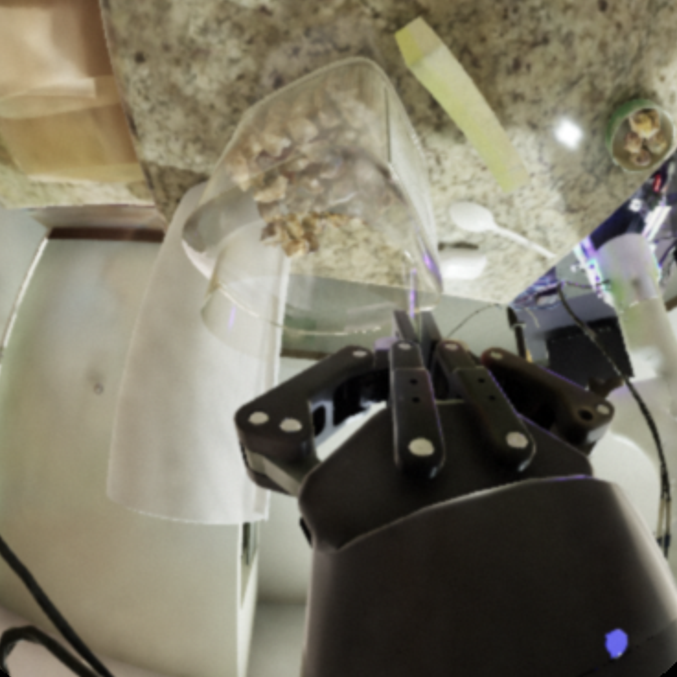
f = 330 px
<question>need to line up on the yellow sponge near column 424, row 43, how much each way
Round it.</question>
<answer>Right by 0 inches, up by 6 inches.</answer>
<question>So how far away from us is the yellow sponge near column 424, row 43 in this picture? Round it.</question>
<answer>5 inches.</answer>
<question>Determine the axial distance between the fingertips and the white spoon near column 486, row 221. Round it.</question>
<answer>6 inches.</answer>
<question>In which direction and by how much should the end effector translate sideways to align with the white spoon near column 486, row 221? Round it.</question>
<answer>Right by 4 inches.</answer>
